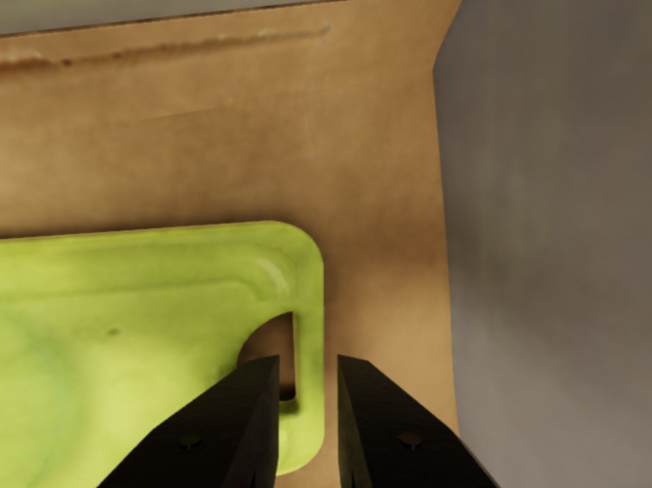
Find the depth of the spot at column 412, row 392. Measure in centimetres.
10.0 centimeters
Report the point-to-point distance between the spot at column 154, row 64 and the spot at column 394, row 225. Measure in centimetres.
6.3 centimeters
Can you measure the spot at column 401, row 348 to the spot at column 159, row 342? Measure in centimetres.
6.9 centimeters
